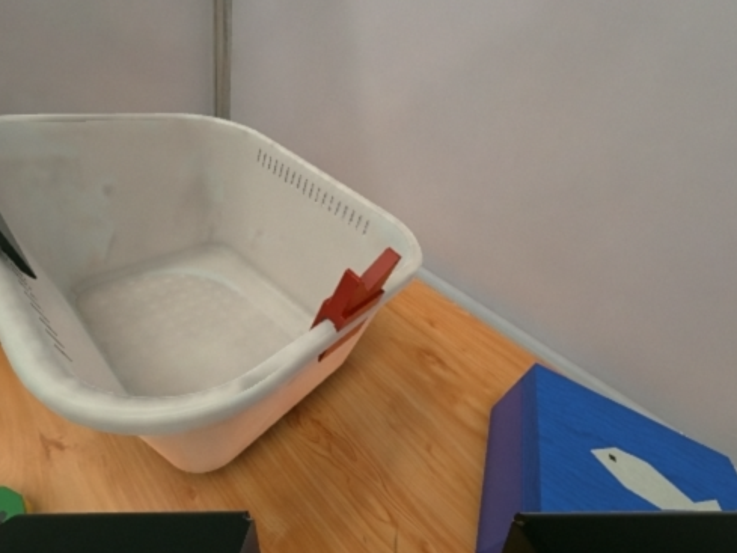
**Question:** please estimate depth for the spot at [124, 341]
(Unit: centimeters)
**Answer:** 29.1

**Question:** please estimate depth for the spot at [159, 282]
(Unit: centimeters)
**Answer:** 36.9

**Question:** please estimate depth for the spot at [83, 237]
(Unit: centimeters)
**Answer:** 31.4

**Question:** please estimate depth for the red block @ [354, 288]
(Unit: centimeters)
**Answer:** 15.9

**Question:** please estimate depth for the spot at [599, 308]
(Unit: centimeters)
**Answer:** 46.1

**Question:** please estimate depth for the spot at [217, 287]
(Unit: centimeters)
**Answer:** 39.5

